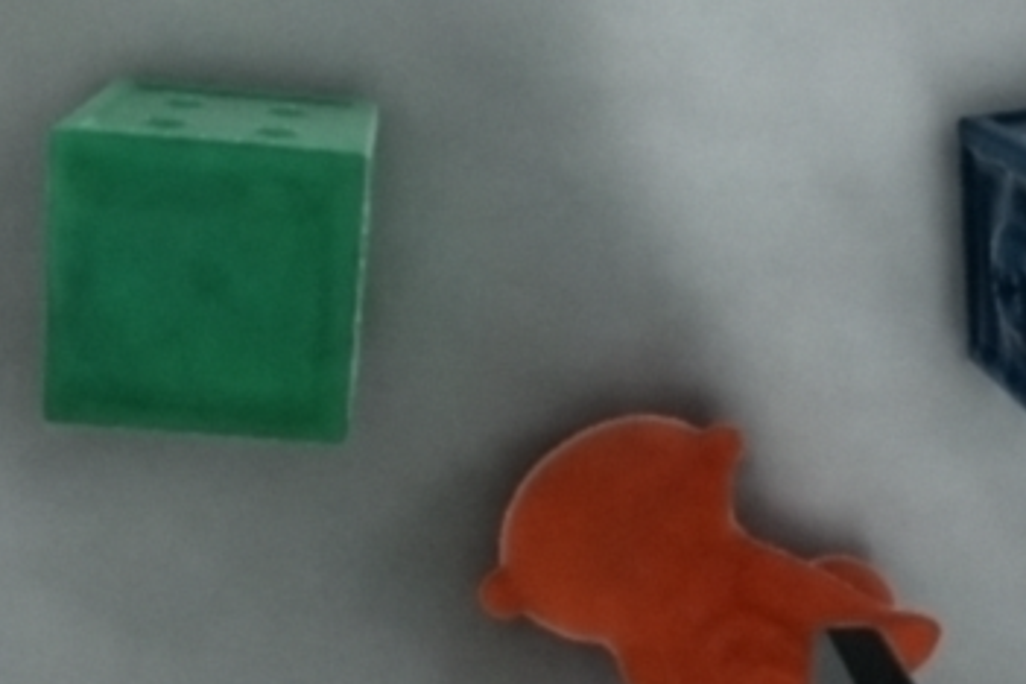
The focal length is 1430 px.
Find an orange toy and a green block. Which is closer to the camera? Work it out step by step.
Orange toy: pixel (676, 632), depth ≈ 28.7 cm
Green block: pixel (200, 200), depth ≈ 24.5 cm
Comparison: 24.5 < 28.7
Closer: green block
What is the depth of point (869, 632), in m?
0.141
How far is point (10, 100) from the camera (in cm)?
29.4
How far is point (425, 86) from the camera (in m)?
0.295
